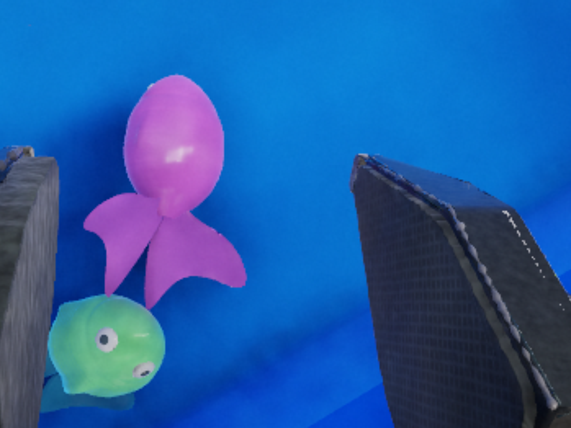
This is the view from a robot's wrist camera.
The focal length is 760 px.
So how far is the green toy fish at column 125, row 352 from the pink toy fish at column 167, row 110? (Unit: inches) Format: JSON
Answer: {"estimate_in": 1.4}
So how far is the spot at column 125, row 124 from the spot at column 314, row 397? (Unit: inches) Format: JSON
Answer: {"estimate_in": 2.5}
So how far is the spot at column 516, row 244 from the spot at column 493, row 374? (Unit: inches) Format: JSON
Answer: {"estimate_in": 0.6}
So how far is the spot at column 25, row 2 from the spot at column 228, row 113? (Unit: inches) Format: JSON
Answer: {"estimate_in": 1.7}
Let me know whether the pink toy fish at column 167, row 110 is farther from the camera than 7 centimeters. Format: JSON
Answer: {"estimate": true}
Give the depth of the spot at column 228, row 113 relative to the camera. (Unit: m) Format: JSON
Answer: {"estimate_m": 0.150}
